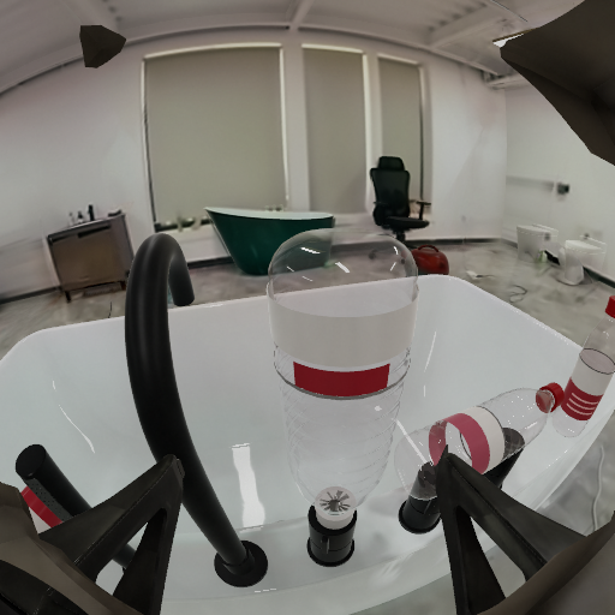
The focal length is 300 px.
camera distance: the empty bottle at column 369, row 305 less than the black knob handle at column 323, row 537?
yes
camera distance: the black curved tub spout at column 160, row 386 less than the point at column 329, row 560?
yes
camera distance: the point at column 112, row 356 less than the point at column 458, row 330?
yes
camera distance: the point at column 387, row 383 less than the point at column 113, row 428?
yes
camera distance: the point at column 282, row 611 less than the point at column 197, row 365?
yes
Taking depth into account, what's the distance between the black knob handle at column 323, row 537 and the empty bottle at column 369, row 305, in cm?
20.7 cm
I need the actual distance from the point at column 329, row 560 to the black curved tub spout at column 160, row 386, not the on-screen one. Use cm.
24.6 cm
